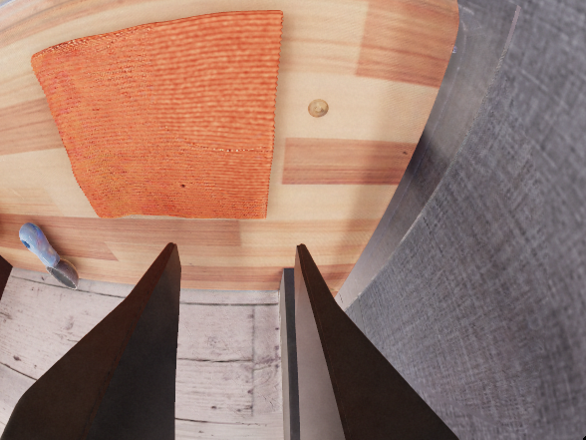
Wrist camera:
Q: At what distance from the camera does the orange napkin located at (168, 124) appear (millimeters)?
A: Maybe 99 millimeters.
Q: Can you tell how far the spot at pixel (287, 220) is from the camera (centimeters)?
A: Estimated at 16.6 centimeters.
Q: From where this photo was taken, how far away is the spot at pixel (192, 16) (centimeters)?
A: 7.0 centimeters or so.
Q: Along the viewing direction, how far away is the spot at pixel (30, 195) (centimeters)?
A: Around 12.5 centimeters.
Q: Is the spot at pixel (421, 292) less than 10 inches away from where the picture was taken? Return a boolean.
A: True
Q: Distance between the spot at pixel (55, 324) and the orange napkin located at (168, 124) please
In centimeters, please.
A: Close to 25.3 centimeters.
